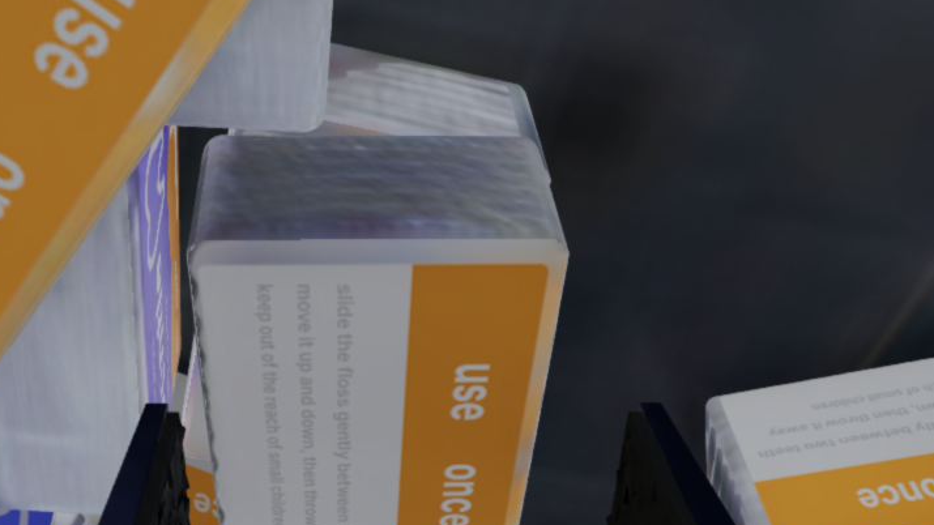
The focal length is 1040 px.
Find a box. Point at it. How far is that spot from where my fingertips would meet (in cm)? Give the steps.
Where the fingertips would meet: at (401, 470), depth ≈ 18.1 cm
Box: at (341, 244), depth ≈ 15.2 cm
Ahead = object depth - fingertip depth = 15.2 - 18.1 = -2.9 cm
Right of the fingertips ≈ -1.1 cm
Down from the fingertips ≈ -3.5 cm
Total distance = √(ahead² + right² + down²) = √((-2.9)² + (-1.1)² + (-3.5)²) = 4.7 cm
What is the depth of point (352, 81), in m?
0.19
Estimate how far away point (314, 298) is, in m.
0.16
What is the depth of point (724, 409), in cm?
25.9
